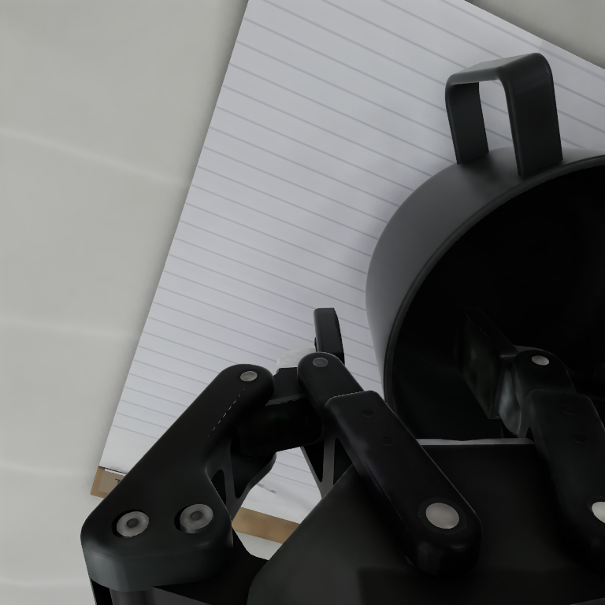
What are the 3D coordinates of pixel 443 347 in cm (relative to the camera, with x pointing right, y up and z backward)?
(7.0, -2.3, -23.9)

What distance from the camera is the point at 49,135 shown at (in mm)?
206

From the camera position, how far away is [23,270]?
0.758 feet

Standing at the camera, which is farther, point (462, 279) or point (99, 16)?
point (462, 279)

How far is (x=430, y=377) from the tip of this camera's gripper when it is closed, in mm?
72

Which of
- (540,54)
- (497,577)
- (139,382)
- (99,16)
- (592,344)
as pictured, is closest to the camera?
(497,577)

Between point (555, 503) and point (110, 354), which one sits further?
point (110, 354)

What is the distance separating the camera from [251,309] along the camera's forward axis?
0.233 m

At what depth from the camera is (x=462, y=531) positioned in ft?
0.227

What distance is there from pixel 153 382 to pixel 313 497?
0.116m

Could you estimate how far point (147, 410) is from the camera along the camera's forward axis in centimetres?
25.4

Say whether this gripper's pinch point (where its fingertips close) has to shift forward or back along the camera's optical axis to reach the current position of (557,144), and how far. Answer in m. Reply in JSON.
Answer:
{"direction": "back", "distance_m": 0.045}

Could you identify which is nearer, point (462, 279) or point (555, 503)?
point (555, 503)

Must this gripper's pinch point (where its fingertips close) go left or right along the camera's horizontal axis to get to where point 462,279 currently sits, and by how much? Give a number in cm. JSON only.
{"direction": "right", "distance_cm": 4.3}

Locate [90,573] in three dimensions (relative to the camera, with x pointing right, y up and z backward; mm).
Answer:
(-34, -43, -76)

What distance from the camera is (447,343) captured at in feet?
0.782

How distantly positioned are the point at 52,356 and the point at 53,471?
7.7 centimetres

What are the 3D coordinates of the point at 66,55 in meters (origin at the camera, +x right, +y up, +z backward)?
(-0.096, 0.100, -0.194)

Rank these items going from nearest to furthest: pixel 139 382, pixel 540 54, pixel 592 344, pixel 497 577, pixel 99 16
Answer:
pixel 497 577, pixel 540 54, pixel 99 16, pixel 592 344, pixel 139 382

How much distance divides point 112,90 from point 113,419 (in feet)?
0.535

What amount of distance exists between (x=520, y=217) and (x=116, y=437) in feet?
0.766

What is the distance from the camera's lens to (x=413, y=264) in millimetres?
143

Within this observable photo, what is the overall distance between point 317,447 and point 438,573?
0.200ft

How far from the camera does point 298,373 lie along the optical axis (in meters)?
0.124

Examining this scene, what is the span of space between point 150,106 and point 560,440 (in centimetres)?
19.4

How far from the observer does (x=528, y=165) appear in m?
0.130

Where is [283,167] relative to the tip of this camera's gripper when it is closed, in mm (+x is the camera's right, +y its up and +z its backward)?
(-41, 69, -34)
